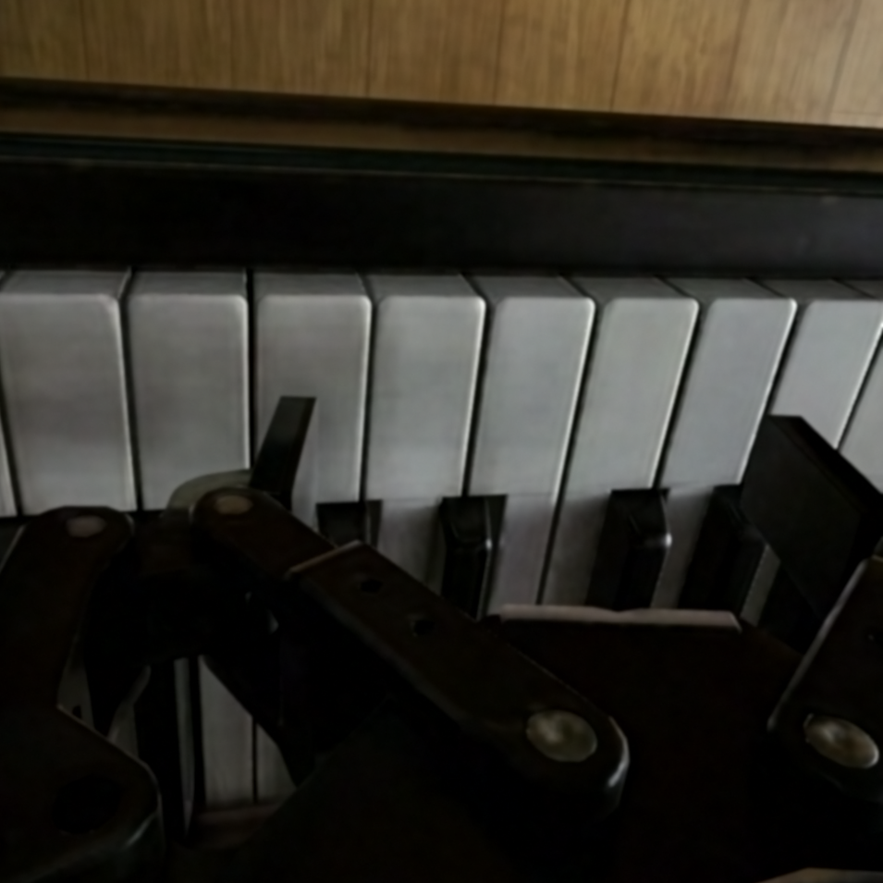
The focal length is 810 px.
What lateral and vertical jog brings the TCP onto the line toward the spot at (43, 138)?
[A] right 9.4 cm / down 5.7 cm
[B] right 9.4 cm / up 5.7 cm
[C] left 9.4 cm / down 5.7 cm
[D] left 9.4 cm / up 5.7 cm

[D] left 9.4 cm / up 5.7 cm

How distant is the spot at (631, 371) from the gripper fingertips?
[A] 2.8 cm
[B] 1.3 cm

[A] 2.8 cm

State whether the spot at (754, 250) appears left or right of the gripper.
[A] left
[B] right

[B] right

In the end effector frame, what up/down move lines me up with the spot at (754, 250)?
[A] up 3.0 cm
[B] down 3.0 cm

[A] up 3.0 cm

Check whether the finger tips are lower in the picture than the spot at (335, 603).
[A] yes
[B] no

[B] no

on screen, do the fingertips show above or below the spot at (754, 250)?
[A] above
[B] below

[B] below

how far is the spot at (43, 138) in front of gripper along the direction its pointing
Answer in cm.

0.9 cm

